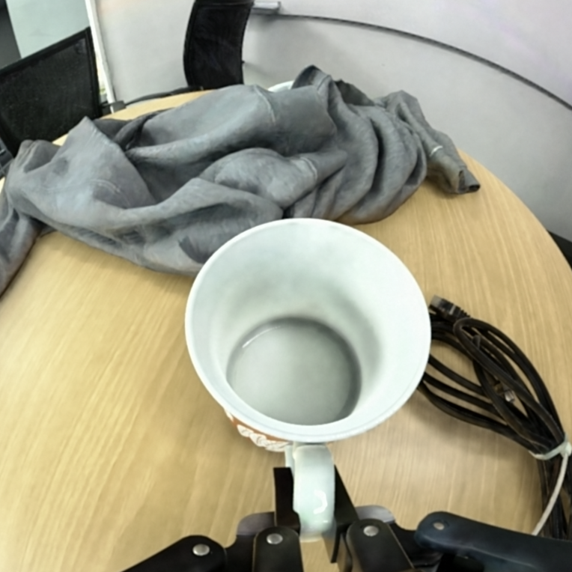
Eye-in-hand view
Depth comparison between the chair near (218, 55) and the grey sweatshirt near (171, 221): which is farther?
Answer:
chair
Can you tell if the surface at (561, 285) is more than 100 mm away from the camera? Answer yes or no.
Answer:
yes
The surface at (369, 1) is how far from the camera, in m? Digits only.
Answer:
0.766
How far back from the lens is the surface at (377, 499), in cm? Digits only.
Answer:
13.9
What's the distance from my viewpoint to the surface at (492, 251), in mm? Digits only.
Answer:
263
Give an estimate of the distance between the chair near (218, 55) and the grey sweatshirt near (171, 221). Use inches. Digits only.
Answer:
39.5
